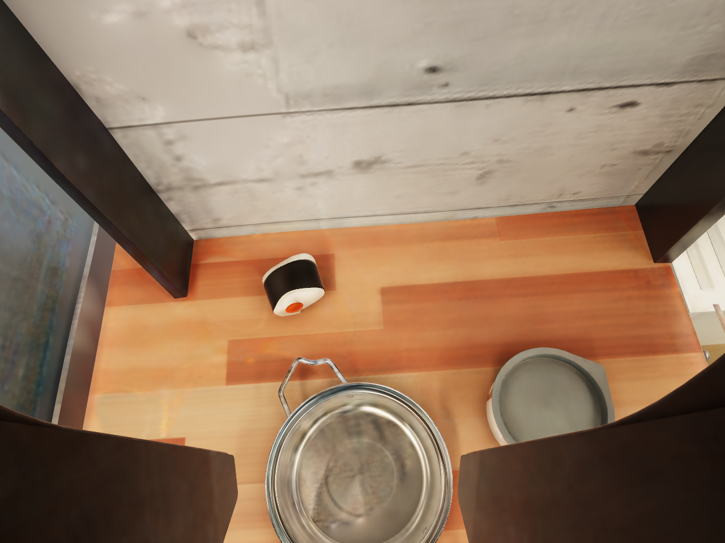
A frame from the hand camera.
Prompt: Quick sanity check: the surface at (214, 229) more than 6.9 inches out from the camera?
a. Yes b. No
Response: a

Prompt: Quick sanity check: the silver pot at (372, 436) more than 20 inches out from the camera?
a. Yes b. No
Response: b

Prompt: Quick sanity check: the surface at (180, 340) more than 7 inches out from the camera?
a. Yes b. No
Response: a

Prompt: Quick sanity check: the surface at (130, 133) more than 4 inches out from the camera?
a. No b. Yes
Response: b

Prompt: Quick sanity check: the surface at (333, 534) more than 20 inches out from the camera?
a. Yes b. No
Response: b

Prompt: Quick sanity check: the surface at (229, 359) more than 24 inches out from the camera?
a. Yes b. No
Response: b

